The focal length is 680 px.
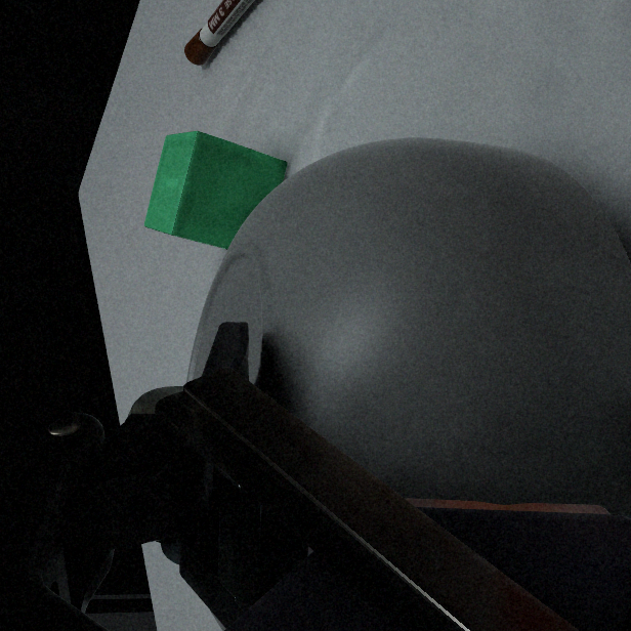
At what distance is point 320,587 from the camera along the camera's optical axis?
0.272ft

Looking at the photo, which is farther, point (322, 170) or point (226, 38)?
point (226, 38)

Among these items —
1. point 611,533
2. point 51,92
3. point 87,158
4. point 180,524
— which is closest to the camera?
point 611,533

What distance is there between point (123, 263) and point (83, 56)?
20.85 inches

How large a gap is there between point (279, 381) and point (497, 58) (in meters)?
0.158

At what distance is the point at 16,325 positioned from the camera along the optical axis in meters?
1.215

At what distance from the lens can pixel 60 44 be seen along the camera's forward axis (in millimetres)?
977

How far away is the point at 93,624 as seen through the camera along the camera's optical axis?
0.074m

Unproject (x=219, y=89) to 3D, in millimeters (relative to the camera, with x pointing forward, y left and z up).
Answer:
(488, 69, 164)

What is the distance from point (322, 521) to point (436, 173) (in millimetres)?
101

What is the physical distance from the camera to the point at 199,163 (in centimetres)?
34.6

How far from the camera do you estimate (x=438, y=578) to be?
0.072 meters

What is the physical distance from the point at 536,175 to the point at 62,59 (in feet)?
3.211

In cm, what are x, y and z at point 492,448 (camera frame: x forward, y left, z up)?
(13.1, -3.3, -2.5)

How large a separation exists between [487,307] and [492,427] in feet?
0.077

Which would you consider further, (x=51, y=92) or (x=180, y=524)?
(x=51, y=92)

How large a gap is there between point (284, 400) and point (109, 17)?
993 mm

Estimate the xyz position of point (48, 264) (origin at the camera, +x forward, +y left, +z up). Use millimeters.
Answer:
(1138, 451, 86)

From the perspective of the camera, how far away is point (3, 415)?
4.317 feet

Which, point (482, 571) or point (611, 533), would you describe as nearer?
point (482, 571)

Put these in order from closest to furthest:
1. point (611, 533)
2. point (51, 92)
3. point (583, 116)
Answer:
point (611, 533) → point (583, 116) → point (51, 92)

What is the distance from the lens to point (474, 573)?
0.073 metres

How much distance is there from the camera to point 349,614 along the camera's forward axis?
8.0 centimetres
